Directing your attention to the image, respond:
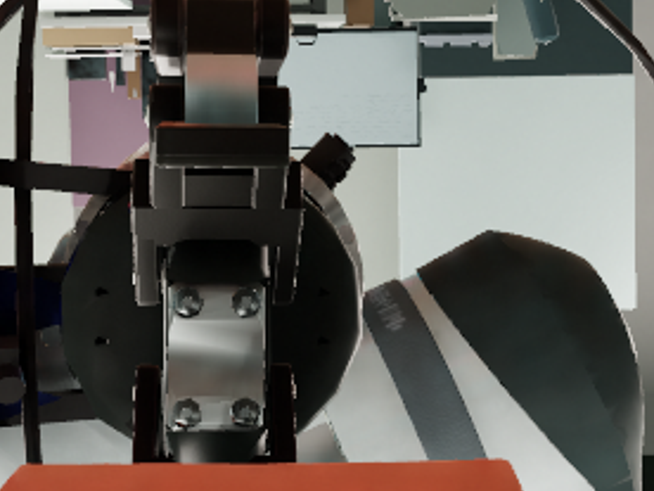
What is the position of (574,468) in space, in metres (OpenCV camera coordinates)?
(0.086, 0.077, 0.484)

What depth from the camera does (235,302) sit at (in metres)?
0.29

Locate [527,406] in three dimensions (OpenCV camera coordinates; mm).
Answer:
(68, 54, 470)

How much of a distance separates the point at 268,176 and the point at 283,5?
0.03 m

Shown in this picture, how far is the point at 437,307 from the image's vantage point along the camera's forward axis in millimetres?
486

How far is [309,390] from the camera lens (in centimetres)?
34.7

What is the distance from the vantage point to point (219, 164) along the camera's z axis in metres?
0.23

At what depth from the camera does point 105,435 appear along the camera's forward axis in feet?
1.33

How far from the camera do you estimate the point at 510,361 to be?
470 millimetres

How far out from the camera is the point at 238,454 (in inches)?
11.61

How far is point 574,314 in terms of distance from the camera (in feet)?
1.56

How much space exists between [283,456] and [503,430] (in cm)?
18.5

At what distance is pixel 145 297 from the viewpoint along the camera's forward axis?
0.31m

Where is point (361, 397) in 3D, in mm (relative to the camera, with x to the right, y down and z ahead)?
(12, 51, 472)
